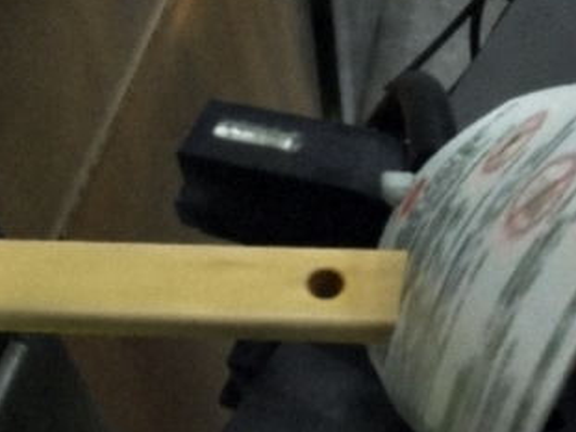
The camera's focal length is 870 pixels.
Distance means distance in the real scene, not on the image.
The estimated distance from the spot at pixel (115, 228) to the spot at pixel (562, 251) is forty-one centimetres.
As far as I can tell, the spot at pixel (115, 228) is forty-seven centimetres from the camera.
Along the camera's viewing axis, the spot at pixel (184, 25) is fifty-four centimetres out.
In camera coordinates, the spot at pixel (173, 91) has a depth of fifty-three centimetres.
